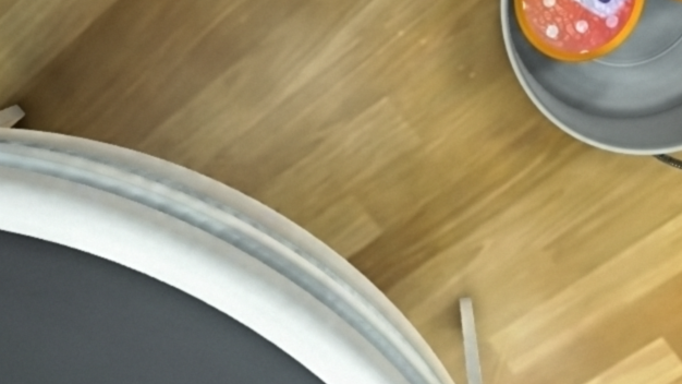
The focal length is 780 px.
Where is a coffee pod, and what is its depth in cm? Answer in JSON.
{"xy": [565, 18], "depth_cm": 30.7}
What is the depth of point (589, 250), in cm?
39.5
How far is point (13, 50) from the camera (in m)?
0.364
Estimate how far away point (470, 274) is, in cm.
40.2
